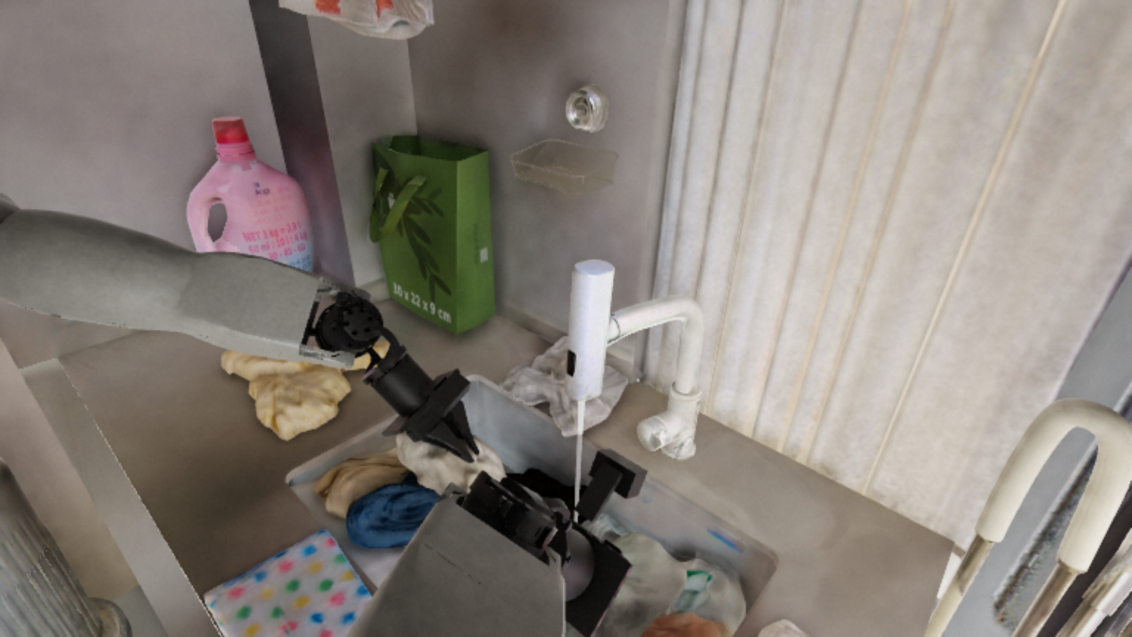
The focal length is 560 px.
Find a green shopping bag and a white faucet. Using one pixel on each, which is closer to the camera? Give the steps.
Green shopping bag: pixel (441, 236), depth ≈ 91.9 cm
White faucet: pixel (591, 319), depth ≈ 53.3 cm
Compare the depths: 53.3 < 91.9
Closer: white faucet
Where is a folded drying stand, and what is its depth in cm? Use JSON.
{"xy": [1085, 531], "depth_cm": 53.4}
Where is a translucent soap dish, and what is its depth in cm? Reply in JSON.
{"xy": [572, 171], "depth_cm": 74.4}
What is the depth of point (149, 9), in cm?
85.1
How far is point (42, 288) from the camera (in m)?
0.525
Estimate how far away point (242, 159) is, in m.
0.930
